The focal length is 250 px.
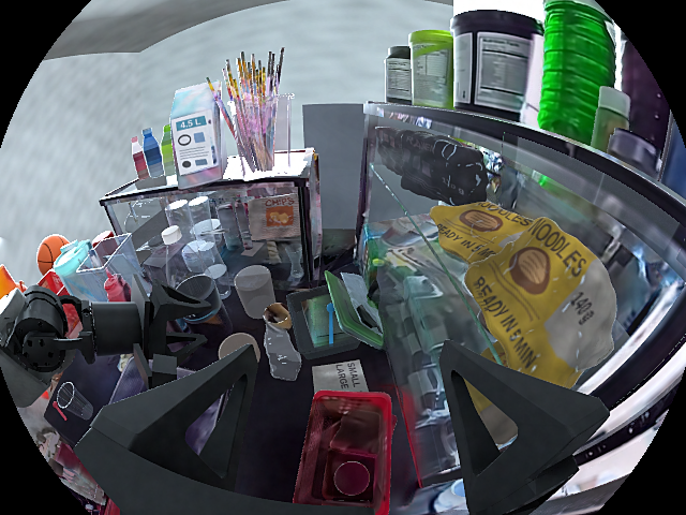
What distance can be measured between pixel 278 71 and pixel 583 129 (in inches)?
17.16

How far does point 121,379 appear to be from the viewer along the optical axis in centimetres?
30.2

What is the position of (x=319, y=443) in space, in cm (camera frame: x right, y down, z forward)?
(-3.6, 29.3, 31.3)

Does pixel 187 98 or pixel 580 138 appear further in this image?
pixel 187 98

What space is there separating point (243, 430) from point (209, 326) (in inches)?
15.93

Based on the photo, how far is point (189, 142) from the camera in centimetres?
37.4

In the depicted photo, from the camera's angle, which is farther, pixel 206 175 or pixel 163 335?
pixel 206 175

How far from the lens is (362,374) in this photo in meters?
0.425

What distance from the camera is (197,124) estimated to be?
364mm

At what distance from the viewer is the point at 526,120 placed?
0.581 feet

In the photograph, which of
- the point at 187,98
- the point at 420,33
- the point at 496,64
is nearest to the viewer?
the point at 496,64

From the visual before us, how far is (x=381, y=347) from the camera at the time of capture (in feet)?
1.451

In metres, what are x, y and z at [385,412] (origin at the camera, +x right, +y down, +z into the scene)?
(0.064, 0.235, 0.323)

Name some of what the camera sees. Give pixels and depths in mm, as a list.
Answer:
- green box lid (358,328): 425 mm

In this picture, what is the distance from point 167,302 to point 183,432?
0.207m

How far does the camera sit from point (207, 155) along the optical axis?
40.9 cm

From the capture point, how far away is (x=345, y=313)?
16.96 inches

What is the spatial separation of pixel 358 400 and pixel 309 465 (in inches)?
5.01
